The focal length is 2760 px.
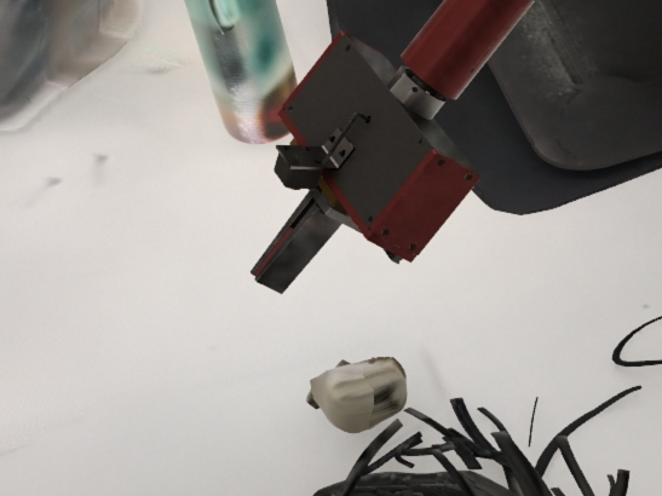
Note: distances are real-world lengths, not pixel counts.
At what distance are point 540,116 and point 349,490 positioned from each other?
456 millimetres

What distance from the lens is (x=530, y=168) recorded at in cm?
221.1

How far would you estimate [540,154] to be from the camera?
2.200m

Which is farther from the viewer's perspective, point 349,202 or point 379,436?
point 379,436

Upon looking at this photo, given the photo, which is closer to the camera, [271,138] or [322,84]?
[322,84]

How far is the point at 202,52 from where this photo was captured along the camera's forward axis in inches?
88.54

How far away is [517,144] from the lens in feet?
7.339

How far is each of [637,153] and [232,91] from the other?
334 mm

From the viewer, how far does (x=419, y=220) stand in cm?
177.2

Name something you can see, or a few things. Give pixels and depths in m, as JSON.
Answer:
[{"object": "thin black strip", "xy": [568, 432], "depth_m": 1.975}, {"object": "teal water bottle", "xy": [251, 116], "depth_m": 2.270}]

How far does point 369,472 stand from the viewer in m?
1.945

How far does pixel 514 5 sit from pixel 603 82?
480mm

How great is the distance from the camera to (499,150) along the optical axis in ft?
7.333

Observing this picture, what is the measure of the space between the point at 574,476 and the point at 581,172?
38.7 cm

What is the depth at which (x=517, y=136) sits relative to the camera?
224.5 cm

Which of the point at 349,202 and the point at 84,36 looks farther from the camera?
the point at 84,36

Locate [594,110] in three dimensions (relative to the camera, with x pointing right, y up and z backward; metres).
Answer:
(0.213, 0.111, -2.225)

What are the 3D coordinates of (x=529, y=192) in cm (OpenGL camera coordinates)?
(15.7, 4.4, -218.8)
